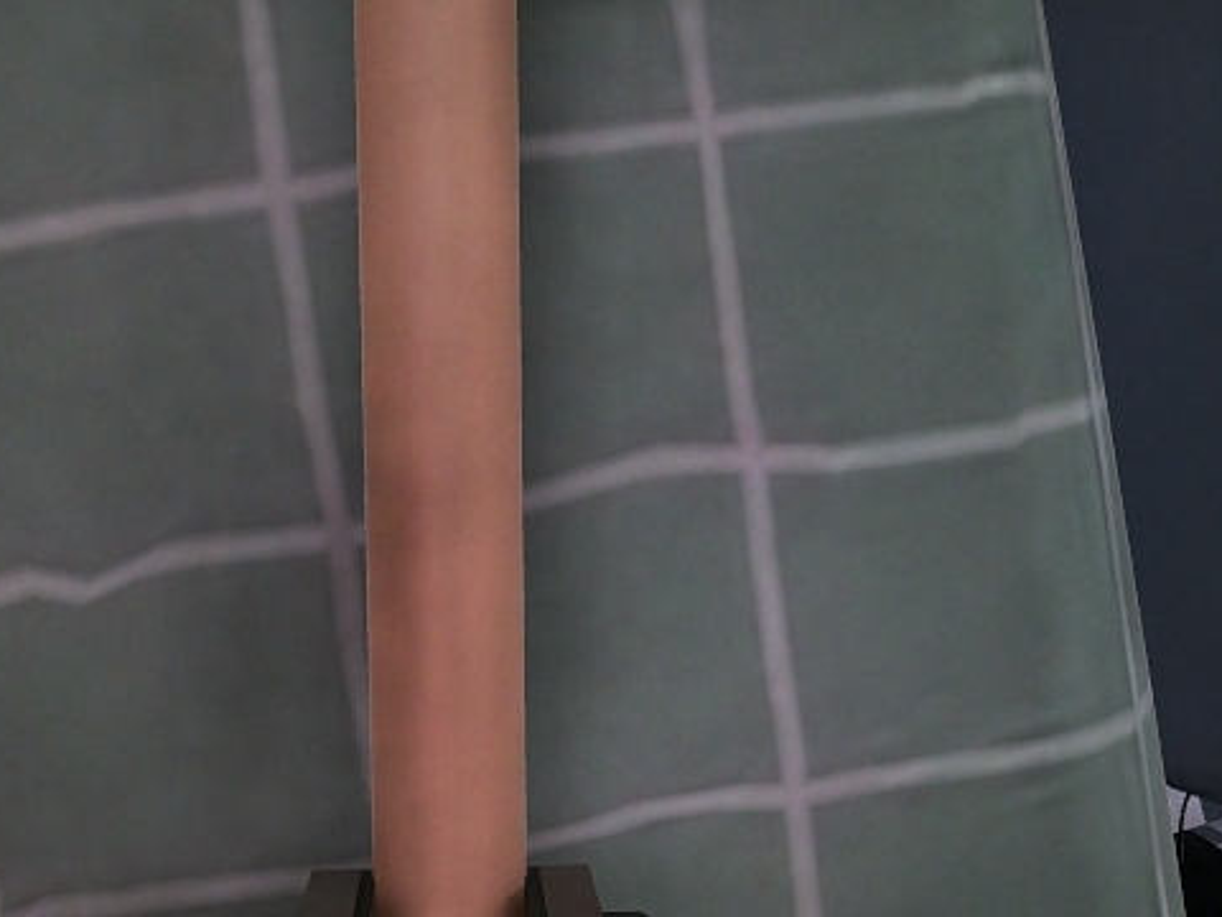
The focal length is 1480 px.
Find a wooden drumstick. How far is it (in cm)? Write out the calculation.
Location: (418, 625)
Edges: (364, 460), (521, 456)
Apparent size = √((521 - 364)² + (460 - 456)²) = 157 px
Real size ≈ 1.5 cm
Distance = focal length × real size / apparent size = 1480 × 1.5 / 157 = 14.1 cm
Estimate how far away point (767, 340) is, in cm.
16.9
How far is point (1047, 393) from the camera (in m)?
0.173
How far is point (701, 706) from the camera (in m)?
0.173
